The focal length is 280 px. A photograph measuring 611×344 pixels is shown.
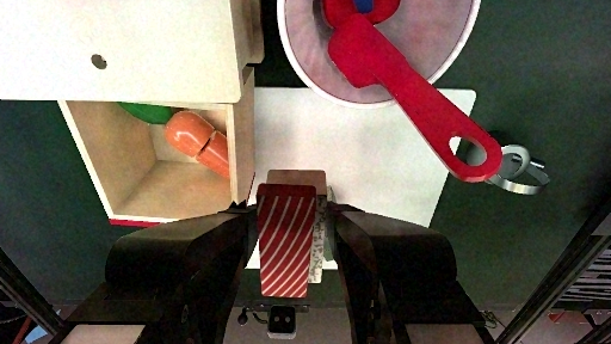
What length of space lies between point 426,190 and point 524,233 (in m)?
0.176

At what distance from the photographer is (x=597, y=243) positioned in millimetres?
365

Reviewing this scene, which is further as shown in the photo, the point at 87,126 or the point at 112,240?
the point at 112,240

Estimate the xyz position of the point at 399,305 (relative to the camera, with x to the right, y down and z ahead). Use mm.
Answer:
(20, 29, 60)

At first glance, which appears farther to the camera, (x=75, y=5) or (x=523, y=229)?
(x=523, y=229)

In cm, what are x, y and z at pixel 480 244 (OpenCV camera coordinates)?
(25.0, 10.3, 39.5)

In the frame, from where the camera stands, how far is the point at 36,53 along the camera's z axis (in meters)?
0.150

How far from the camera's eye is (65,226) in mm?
378

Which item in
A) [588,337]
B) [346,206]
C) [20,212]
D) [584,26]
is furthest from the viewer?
[588,337]

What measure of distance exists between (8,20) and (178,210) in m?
0.160

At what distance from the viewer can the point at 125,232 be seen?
0.384 metres

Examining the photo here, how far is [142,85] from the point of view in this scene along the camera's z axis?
0.523 feet

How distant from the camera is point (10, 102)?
0.279 metres

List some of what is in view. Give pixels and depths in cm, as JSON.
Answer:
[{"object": "silver metal container", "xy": [512, 166], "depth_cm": 29.7}, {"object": "red utensil", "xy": [347, 49], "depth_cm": 19.1}]

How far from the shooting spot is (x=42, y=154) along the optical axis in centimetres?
31.4

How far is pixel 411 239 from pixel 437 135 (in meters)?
0.080

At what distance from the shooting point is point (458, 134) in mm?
131

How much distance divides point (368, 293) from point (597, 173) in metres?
0.395
